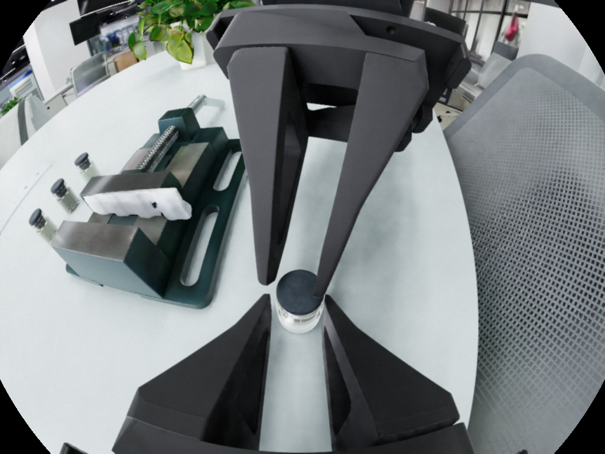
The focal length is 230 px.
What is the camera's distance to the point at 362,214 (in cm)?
15.6

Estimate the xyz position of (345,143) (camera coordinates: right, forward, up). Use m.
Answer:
(0.041, 0.209, 0.079)

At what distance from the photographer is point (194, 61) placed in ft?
1.364

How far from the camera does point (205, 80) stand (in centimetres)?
35.2

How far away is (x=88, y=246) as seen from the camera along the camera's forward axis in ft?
0.274

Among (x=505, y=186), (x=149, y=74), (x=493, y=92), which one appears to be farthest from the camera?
(x=149, y=74)

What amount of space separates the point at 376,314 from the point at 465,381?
0.070 metres

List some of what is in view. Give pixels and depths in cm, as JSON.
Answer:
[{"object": "glass vial", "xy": [68, 204], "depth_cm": 14.8}, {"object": "white padding strip", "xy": [142, 207], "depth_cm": 11.1}, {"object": "light grey flat strip", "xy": [44, 167], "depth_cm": 21.4}, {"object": "black rubber stopper", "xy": [298, 289], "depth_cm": 8.8}]

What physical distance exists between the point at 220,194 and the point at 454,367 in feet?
0.599

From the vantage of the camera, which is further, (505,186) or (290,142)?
(505,186)

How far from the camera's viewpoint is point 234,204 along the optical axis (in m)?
0.153

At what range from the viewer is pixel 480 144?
191 millimetres

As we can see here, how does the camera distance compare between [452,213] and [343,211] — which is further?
[452,213]

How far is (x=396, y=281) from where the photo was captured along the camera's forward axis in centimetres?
12.6

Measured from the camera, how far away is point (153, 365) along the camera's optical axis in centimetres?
9.2

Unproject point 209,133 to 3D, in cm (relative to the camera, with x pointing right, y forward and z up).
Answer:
(-8.0, 18.0, 8.1)

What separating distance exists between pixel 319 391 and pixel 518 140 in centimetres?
25.7

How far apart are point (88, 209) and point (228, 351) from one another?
219 millimetres
